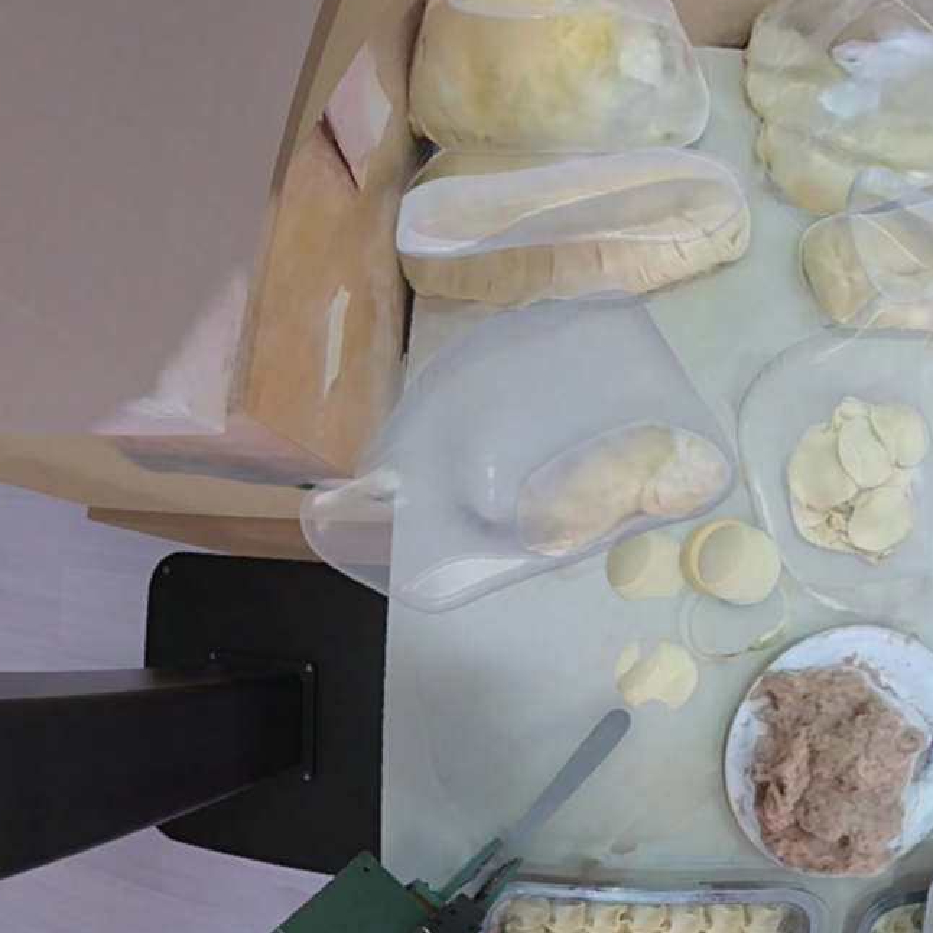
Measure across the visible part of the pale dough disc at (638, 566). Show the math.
Physical span ≈ 6.4 cm
Edges: (606, 572), (678, 560)
Apparent span = √((678 - 606)² + (572 - 560)²) = 73 px
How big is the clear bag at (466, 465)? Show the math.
Physical span ≈ 33.2 cm
Edges: (302, 528), (690, 381)
Apparent span = √((690 - 302)² + (528 - 381)²) = 415 px
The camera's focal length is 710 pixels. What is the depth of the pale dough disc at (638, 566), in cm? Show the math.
Depth = focal length × physical span / apparent span = 710 × 6.4 / 73 = 62.2 cm
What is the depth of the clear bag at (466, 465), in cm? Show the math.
Depth = focal length × physical span / apparent span = 710 × 33.2 / 415 = 56.8 cm
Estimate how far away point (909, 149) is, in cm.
62.3
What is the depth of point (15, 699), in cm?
39.2
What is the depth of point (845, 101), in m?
0.617
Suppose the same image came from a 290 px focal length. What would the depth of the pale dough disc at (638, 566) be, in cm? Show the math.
Depth = focal length × physical span / apparent span = 290 × 6.4 / 73 = 25.4 cm
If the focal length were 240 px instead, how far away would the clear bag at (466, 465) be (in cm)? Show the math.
Depth = focal length × physical span / apparent span = 240 × 33.2 / 415 = 19.2 cm
